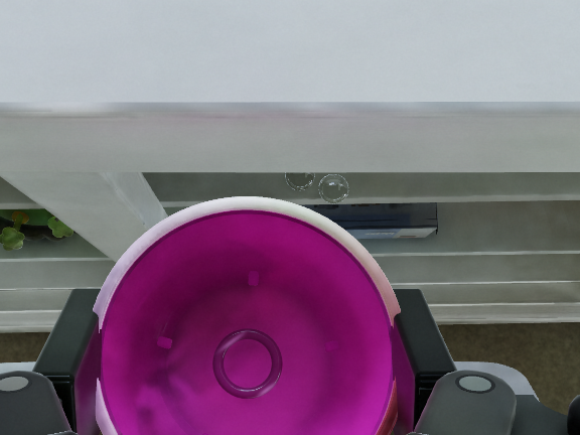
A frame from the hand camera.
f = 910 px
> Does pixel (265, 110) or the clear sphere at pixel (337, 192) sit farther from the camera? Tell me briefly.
Farther: the clear sphere at pixel (337, 192)
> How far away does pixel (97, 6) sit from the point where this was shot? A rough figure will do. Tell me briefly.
About 0.21 m from the camera.
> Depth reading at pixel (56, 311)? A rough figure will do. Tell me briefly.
I'd estimate 1.19 m.
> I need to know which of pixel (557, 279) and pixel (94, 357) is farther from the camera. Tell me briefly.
Pixel (557, 279) is further away.
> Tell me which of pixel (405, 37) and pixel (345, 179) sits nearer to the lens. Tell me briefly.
Looks like pixel (405, 37).
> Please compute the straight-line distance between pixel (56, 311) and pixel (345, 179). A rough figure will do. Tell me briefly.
Looks like 0.70 m.
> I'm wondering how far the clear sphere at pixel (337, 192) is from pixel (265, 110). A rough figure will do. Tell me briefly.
Somewhere around 0.39 m.
